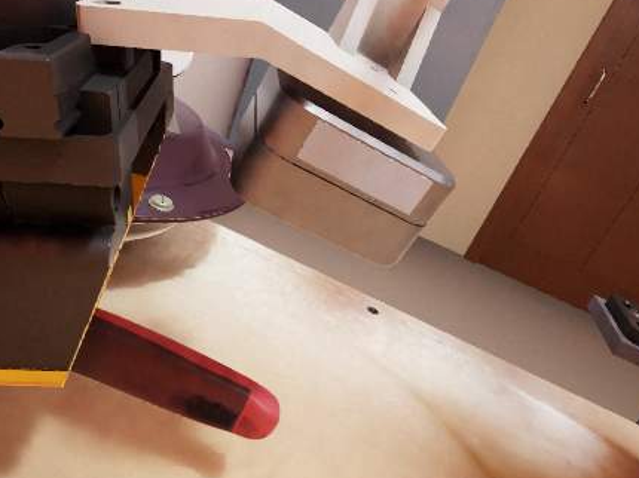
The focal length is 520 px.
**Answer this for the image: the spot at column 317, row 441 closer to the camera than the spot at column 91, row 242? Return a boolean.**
False

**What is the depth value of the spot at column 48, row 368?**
0.111 m

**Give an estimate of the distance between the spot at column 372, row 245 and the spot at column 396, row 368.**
0.176 m

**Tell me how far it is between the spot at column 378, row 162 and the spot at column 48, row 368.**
0.084 m

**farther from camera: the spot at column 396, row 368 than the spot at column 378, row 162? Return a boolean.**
True

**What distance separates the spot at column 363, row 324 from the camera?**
0.296 m

